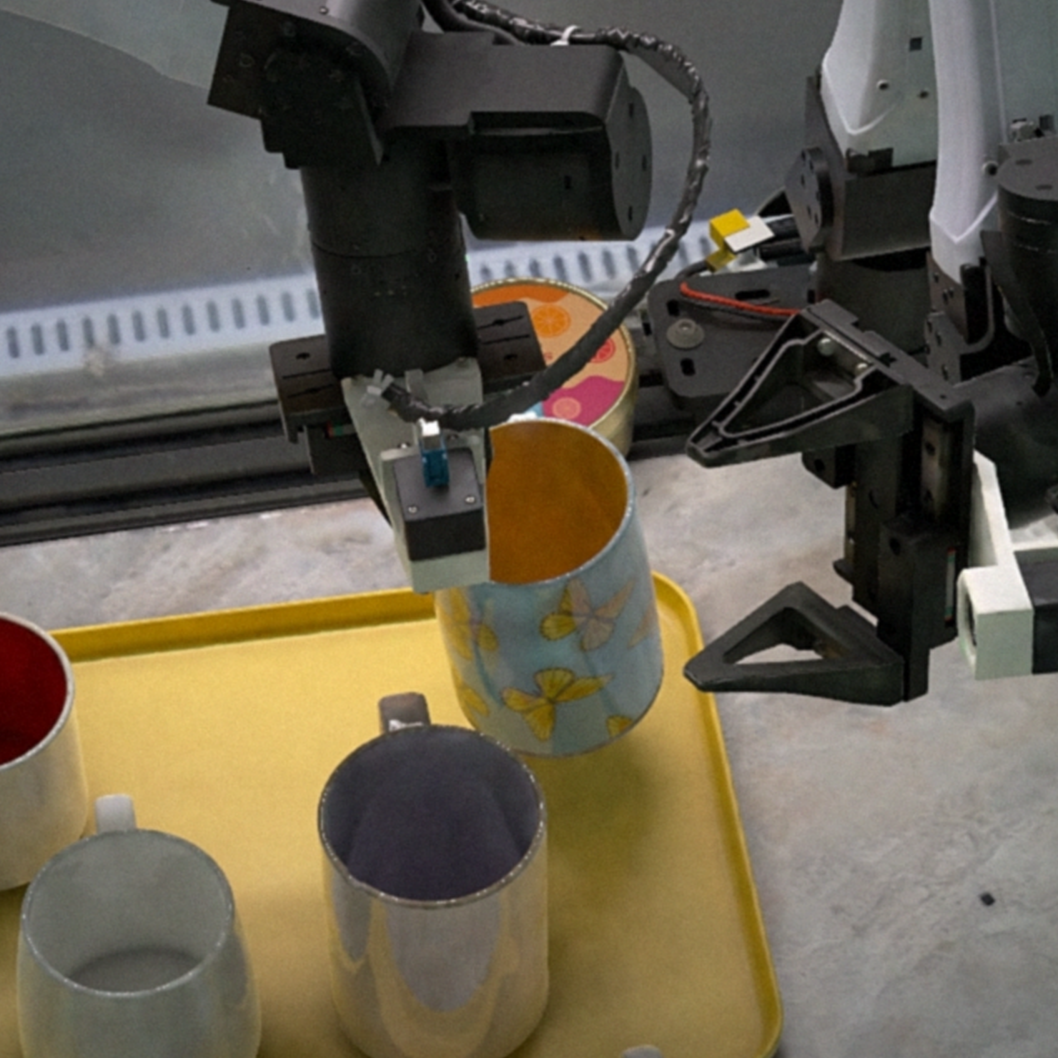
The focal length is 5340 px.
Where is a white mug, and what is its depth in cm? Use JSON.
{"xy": [187, 1012], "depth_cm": 200.3}
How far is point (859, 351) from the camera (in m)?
1.877
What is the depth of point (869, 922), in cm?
212.1
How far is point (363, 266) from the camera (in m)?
1.976
